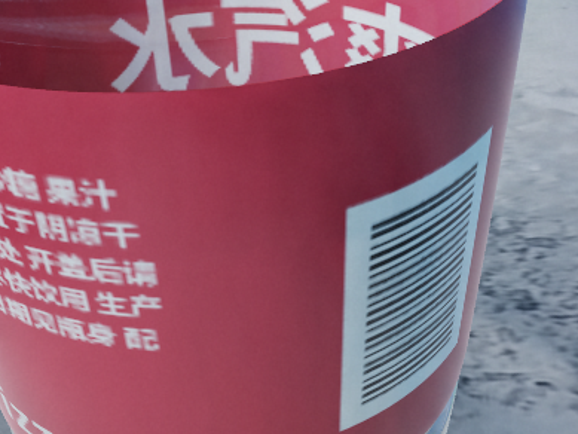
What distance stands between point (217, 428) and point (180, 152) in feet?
0.110

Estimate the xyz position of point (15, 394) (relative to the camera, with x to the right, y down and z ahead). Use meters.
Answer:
(-0.031, 0.020, 0.089)

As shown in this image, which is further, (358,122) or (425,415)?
(425,415)

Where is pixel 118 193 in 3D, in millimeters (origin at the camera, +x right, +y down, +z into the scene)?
(-14, -2, 62)

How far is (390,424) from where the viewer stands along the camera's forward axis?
0.091m

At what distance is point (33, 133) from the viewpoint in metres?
0.060

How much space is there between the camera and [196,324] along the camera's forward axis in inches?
2.80

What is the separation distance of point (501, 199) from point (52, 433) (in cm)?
25.0

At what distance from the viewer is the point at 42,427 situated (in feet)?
0.292

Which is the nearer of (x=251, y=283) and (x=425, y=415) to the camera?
(x=251, y=283)

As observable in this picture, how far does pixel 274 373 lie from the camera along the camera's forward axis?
0.251ft

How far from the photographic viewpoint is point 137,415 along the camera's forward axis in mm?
80

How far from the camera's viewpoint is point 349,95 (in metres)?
0.061

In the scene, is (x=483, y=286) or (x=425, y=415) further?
(x=483, y=286)

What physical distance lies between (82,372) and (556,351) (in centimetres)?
20.2

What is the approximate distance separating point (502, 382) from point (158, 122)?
203 millimetres

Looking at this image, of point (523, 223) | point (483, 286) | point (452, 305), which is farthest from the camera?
point (523, 223)

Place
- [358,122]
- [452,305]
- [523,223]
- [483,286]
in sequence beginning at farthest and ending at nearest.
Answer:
[523,223], [483,286], [452,305], [358,122]

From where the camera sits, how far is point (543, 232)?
0.295 metres

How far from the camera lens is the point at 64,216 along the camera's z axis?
0.065 metres

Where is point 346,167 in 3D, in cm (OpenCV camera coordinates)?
(0.5, -0.4, 6.5)

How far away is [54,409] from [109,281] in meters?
0.024
